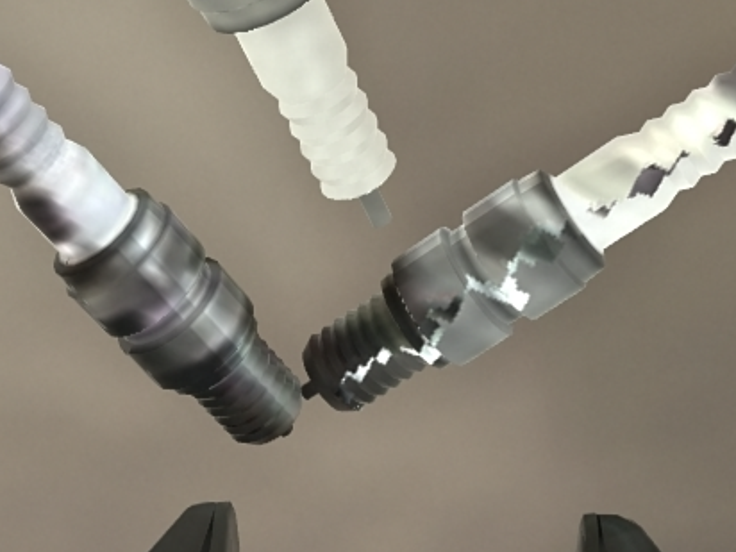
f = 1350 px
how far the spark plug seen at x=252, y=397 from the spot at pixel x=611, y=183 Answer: distance from the spark plug seen at x=252, y=397 to the spot at pixel x=611, y=183 is roughly 5.9 centimetres
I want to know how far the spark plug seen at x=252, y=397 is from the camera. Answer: The depth at the spark plug seen at x=252, y=397 is 19.5 centimetres.
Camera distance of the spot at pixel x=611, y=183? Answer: The distance from the camera to the spot at pixel x=611, y=183 is 18.2 centimetres.
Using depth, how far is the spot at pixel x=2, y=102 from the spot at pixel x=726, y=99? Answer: The actual distance between the spot at pixel x=2, y=102 and the spot at pixel x=726, y=99 is close to 9.4 centimetres.
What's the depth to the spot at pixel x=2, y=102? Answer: The distance between the lens and the spot at pixel x=2, y=102 is 16.8 centimetres.
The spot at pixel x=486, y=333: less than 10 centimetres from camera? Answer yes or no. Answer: No.
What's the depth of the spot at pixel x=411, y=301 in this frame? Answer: The estimated depth of the spot at pixel x=411, y=301 from the camera is 18.8 centimetres.
